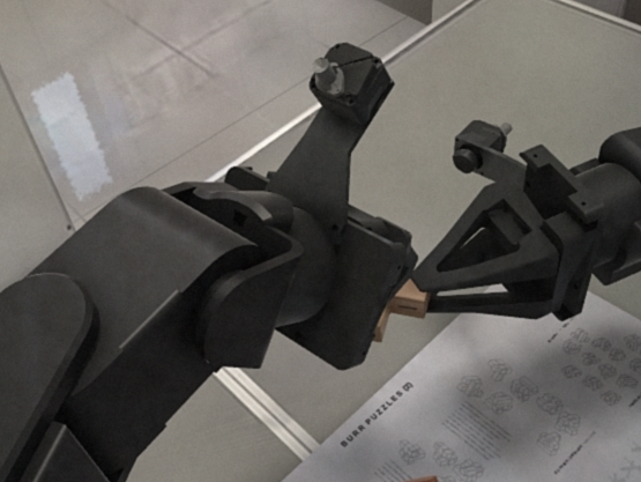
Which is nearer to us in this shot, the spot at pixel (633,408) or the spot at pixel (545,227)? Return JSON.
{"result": "spot at pixel (545,227)"}
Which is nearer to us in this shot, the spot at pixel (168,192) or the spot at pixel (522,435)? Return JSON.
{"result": "spot at pixel (168,192)"}
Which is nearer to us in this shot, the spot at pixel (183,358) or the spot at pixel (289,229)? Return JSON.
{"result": "spot at pixel (183,358)"}
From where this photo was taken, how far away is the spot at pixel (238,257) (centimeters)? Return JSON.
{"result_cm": 30.7}
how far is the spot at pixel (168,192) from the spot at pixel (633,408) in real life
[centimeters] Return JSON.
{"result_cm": 43.2}
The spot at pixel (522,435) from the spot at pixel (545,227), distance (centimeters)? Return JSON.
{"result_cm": 20.7}
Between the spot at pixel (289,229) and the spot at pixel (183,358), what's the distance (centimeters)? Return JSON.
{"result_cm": 7.9}
